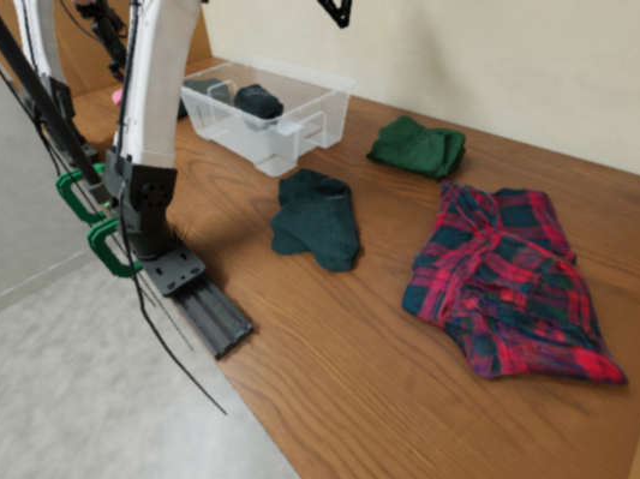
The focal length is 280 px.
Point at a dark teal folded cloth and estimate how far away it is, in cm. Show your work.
Pixel: (330, 217)
Edge pixels: (281, 207), (357, 232)
Apparent size = √((357 - 281)² + (232 - 207)²) = 80 px
Real size ≈ 13.8 cm
Depth = focal length × real size / apparent size = 280 × 13.8 / 80 = 48.3 cm
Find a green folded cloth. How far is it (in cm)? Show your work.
Pixel: (405, 137)
Edge pixels: (378, 135), (460, 160)
Apparent size = √((460 - 378)² + (160 - 135)²) = 86 px
Real size ≈ 17.3 cm
Depth = focal length × real size / apparent size = 280 × 17.3 / 86 = 56.3 cm
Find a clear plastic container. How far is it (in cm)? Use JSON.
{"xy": [311, 93], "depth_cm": 73.3}
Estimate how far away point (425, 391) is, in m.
0.32
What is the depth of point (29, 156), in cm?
113.0
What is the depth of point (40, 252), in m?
1.33
